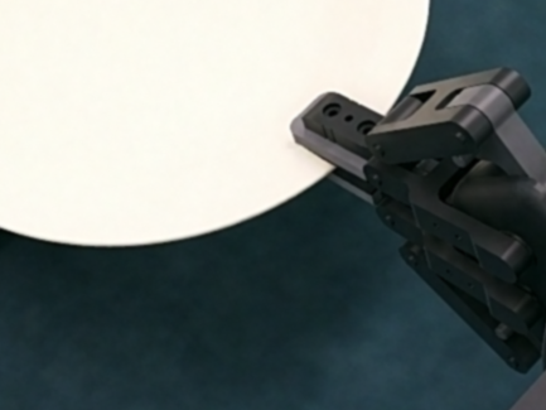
Query: Check: point (467,58) nearer than 910 mm to camera?
Result: yes
Query: Need depth of point (394,212) from the camera.
Result: around 482 mm
Query: Give the depth of point (220,217) relative to the camera.
Result: around 486 mm
Query: Report the depth value at point (223,33).
Result: around 546 mm
Query: How far from the camera would you say point (232,295) is?
Result: around 571 mm
Query: Estimate how far from the lens point (146,30) is.
Result: around 550 mm
Query: Q: distance between point (173,193) and point (467,58)?
Result: around 179 mm
Query: What's the distance to point (173,193) from the camera position?
Result: around 497 mm
